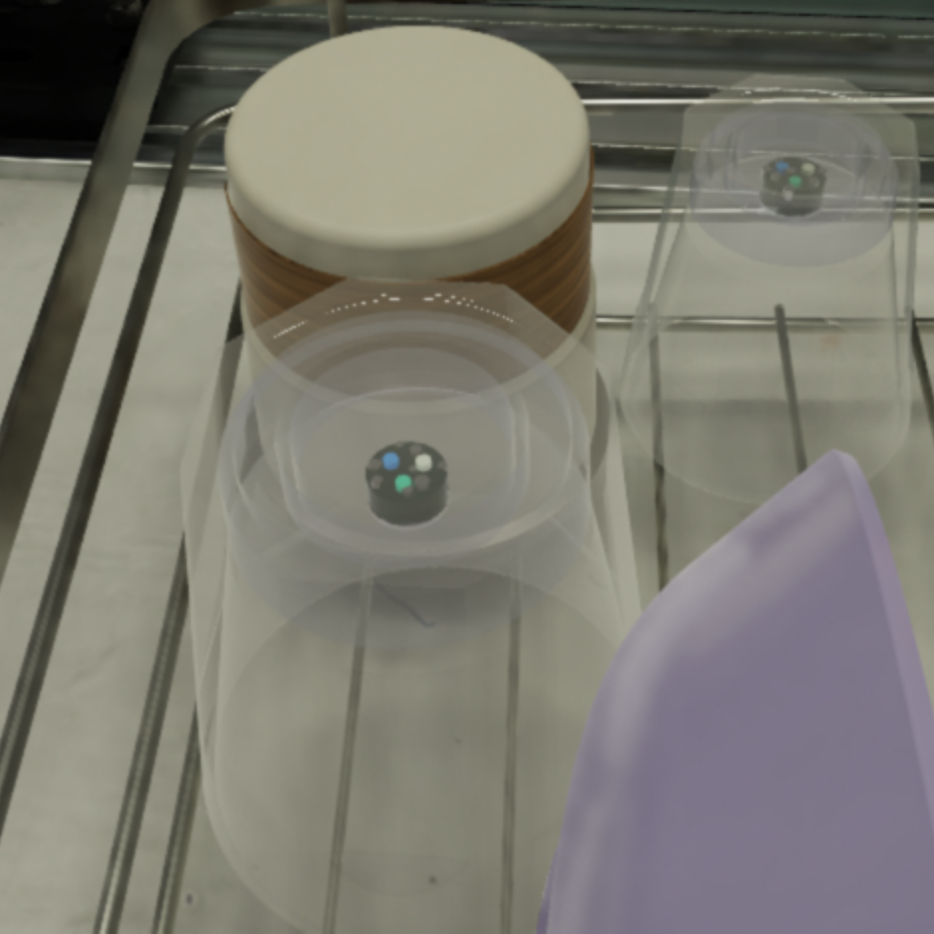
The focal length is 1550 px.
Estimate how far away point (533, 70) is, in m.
0.29
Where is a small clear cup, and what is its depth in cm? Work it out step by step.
Location: (736, 400)
Edges: (646, 283), (913, 297)
Apparent span = sqrt((913 - 646)**2 + (297 - 283)**2) = 267 px
Physical span ~ 5.1 cm
Depth = focal length * physical span / apparent span = 1550 * 5.1 / 267 = 29.6 cm
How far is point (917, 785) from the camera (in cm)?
8.0
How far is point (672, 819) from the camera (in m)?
0.09
